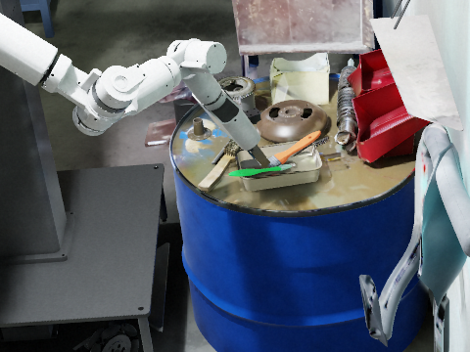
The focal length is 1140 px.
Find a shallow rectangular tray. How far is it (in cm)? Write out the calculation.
Position in the image: (311, 167)
Endpoints: (250, 190), (321, 160)
Size in the image = sqrt((321 - 250)^2 + (190 - 160)^2) = 77 px
Physical size ≈ 16.2 cm
Distance = focal length * physical size / size in the image = 1140 * 16.2 / 77 = 239.8 cm
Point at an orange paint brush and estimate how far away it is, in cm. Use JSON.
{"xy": [279, 159], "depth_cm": 242.9}
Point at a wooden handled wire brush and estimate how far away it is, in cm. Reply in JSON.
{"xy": [222, 163], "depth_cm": 246.2}
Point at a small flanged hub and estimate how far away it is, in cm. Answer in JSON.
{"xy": [203, 131], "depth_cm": 258.1}
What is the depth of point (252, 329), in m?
2.518
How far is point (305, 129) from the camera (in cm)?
251.3
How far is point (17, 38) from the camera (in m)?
1.861
